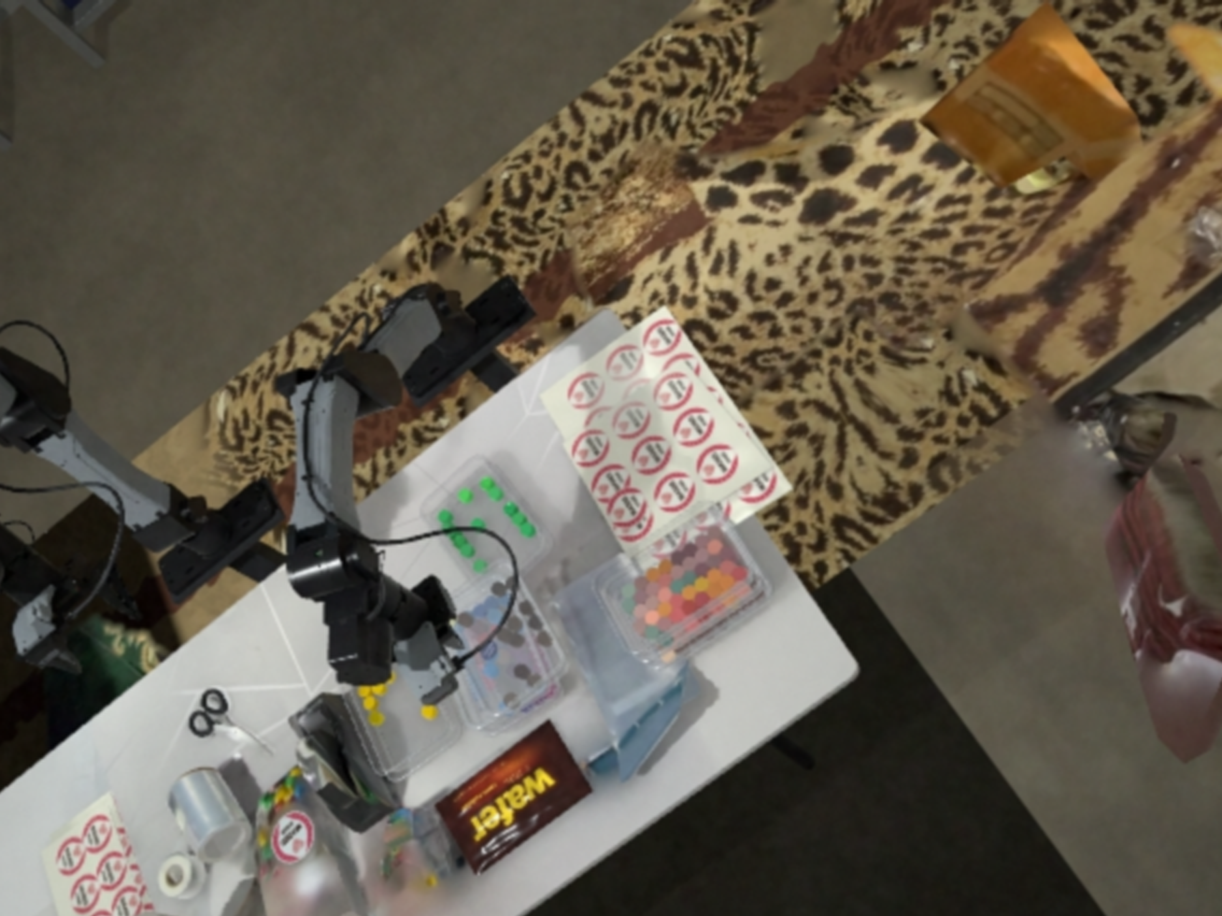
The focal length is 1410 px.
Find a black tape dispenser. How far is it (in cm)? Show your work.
Position in the image: (332, 764)
Edges: (306, 703), (369, 829)
Span in the image = √((369 - 306)² + (829 - 703)²) = 141 px
Actual span ≈ 17.7 cm
Distance from the camera = focal length · actual span / span in the image = 1410 · 17.7 / 141 = 177.0 cm
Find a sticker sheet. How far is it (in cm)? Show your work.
Position in the image: (629, 469)
Edges: (594, 497), (727, 412)
Span in the image = √((727 - 594)² + (497 - 412)²) = 158 px
Actual span ≈ 19.7 cm
Distance from the camera = focal length · actual span / span in the image = 1410 · 19.7 / 158 = 175.8 cm
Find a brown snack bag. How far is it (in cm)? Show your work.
Position in the image: (521, 781)
Edges: (454, 840), (571, 754)
Span in the image = √((571 - 454)² + (840 - 754)²) = 145 px
Actual span ≈ 17.7 cm
Distance from the camera = focal length · actual span / span in the image = 1410 · 17.7 / 145 = 172.1 cm
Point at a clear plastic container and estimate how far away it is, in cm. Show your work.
Position in the image: (633, 603)
Edges: (608, 620), (735, 536)
Span in the image = √((735 - 608)² + (620 - 536)²) = 152 px
Actual span ≈ 17.0 cm
Distance from the camera = focal length · actual span / span in the image = 1410 · 17.0 / 152 = 157.7 cm
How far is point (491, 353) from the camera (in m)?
1.97
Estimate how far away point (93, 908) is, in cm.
191.1
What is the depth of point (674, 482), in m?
1.72
